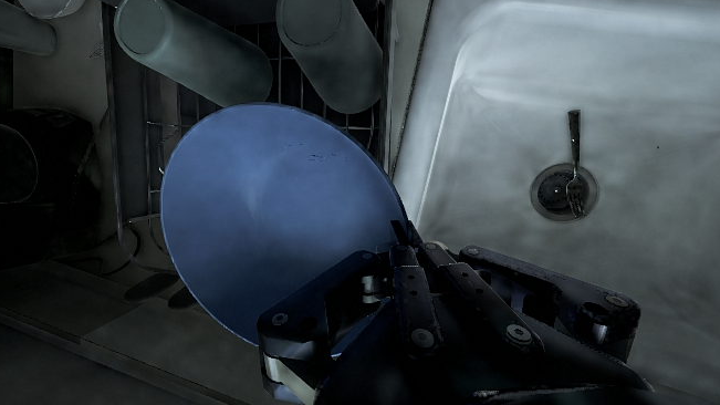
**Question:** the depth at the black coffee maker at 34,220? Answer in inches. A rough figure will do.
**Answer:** about 15 inches

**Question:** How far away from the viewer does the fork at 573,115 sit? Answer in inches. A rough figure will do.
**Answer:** about 18 inches

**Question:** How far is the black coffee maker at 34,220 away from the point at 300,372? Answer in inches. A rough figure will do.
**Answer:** about 22 inches

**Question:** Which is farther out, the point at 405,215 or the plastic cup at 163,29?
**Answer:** the plastic cup at 163,29

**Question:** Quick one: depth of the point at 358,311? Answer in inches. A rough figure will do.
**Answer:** about 5 inches

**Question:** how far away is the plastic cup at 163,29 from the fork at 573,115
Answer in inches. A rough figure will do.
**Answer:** about 24 inches

